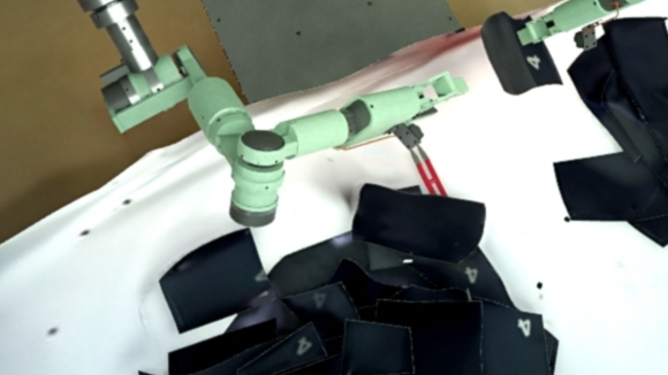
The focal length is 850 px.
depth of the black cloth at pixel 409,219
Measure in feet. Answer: 4.8 feet
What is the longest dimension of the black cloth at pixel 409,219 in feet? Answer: 0.7 feet
